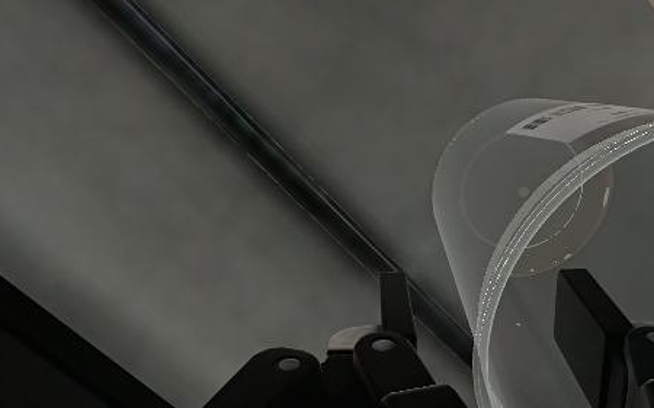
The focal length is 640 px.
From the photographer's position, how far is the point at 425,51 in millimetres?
262

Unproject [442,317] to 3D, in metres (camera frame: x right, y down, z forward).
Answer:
(0.053, 0.052, 0.285)

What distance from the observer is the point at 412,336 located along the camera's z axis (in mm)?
132

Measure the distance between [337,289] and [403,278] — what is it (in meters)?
0.133

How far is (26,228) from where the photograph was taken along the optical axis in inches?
10.91

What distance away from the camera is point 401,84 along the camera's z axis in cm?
26.5

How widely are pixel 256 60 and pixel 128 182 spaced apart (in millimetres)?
74

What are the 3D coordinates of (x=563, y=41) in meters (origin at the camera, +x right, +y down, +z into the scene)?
(0.099, -0.068, 0.262)

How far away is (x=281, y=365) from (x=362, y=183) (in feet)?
0.540

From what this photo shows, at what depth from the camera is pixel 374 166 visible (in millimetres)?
275

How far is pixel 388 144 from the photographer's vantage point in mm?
272

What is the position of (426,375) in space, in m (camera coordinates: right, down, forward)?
(0.018, 0.031, 0.111)

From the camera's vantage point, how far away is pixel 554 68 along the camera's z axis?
0.266m

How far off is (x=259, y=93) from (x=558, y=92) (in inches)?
4.99

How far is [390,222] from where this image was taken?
0.283 meters

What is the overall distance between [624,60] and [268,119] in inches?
6.03

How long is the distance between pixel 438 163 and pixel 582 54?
0.248 ft

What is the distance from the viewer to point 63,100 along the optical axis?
263mm
